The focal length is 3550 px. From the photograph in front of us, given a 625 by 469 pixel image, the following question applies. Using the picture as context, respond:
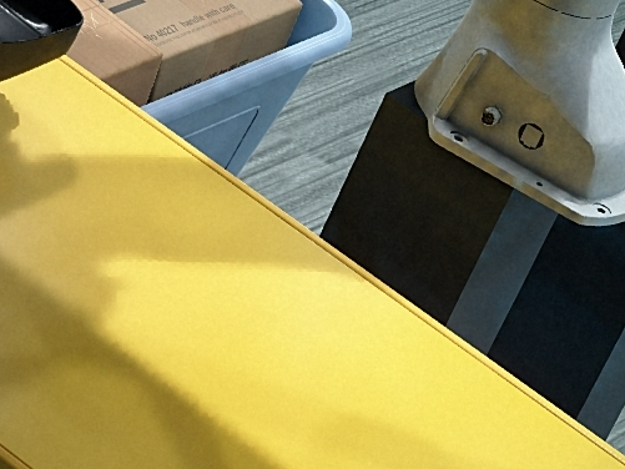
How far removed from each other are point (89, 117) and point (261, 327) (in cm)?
27.6

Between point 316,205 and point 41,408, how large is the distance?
1.998m

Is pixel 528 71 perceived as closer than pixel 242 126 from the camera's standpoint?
Yes

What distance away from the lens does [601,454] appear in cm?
277.6

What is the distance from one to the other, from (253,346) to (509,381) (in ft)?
0.747

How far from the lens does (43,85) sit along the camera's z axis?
292.1 centimetres

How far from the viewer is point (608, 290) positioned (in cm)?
352.8

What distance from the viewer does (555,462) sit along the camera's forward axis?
8.995 ft

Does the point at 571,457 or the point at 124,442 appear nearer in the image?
the point at 124,442

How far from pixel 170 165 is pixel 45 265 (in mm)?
229

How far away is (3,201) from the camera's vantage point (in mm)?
2749

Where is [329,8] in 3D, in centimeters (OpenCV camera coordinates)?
(1.9, -24.2, 379.7)

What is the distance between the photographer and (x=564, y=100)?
2.936 meters

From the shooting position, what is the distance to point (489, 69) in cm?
294.8

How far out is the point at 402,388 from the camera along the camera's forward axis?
274.5 cm

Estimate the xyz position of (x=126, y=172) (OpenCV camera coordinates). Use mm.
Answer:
(-149, -50, 2856)

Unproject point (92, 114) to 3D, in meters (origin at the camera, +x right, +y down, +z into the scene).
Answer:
(-0.180, -0.099, 2.914)

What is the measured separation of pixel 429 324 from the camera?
9.320ft

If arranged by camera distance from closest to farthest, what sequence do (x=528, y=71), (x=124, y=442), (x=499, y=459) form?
1. (x=124, y=442)
2. (x=499, y=459)
3. (x=528, y=71)

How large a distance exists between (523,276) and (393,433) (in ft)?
1.576

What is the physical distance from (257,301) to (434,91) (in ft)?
1.038

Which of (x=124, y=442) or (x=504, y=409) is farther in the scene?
(x=504, y=409)

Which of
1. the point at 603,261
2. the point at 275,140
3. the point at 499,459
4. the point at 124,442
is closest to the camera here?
the point at 124,442
